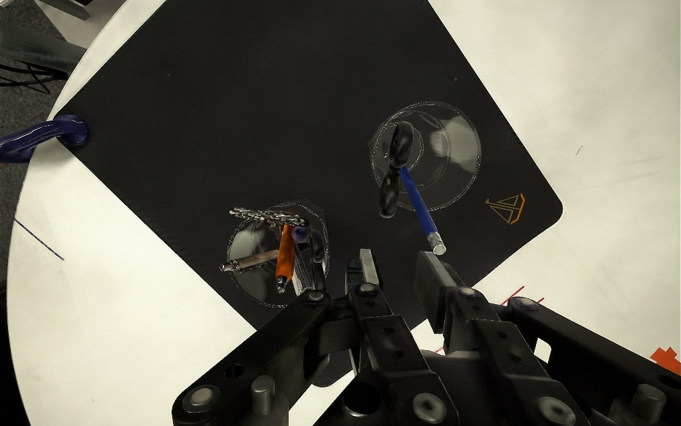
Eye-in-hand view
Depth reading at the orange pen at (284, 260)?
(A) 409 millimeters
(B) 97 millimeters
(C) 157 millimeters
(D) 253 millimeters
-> (D)
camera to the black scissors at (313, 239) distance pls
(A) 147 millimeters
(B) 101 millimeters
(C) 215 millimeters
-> (C)
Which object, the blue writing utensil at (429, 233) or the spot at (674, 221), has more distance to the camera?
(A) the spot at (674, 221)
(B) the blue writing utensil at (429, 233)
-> (A)
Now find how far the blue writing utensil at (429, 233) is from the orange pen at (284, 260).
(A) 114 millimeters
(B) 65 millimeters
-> (A)
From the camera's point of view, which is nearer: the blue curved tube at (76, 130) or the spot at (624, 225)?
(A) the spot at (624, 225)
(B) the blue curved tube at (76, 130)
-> (B)
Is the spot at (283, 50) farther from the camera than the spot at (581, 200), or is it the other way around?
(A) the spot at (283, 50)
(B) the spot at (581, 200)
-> (B)
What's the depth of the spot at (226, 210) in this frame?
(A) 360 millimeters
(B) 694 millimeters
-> (A)
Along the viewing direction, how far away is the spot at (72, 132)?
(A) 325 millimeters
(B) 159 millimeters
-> (A)
